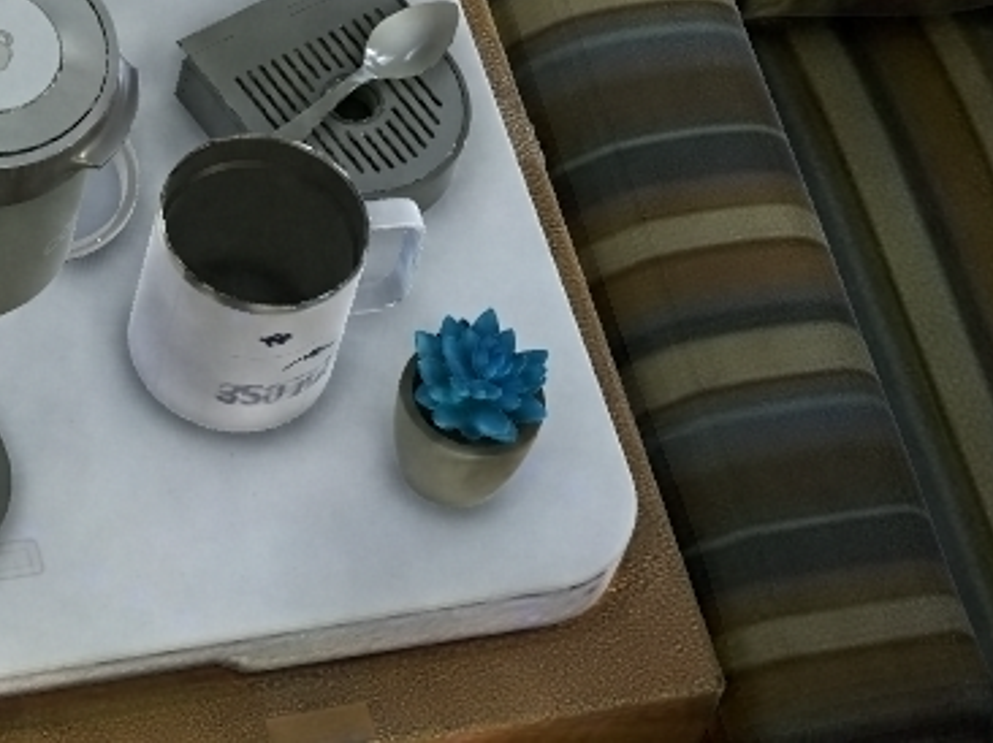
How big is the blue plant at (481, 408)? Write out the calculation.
Real size ≈ 6.3 cm
Endpoints: (393, 408), (544, 408)
Apparent size = 544 - 393 = 151 px
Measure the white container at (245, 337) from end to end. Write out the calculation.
Real size ≈ 12.5 cm
Endpoints: (194, 422), (326, 157)
Apparent size = √((326 - 194)² + (422 - 157)²) = 296 px
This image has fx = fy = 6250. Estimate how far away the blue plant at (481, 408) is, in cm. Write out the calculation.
Distance = focal length × real size / apparent size = 6250 × 6.3 / 151 = 260.8 cm
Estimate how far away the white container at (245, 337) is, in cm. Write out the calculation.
Distance = focal length × real size / apparent size = 6250 × 12.5 / 296 = 263.9 cm
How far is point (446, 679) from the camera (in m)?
2.621
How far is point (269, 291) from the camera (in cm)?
267.6
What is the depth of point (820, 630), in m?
2.680
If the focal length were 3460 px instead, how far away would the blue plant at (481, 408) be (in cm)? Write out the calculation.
Distance = focal length × real size / apparent size = 3460 × 6.3 / 151 = 144.4 cm
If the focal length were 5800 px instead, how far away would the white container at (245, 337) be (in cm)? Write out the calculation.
Distance = focal length × real size / apparent size = 5800 × 12.5 / 296 = 244.9 cm
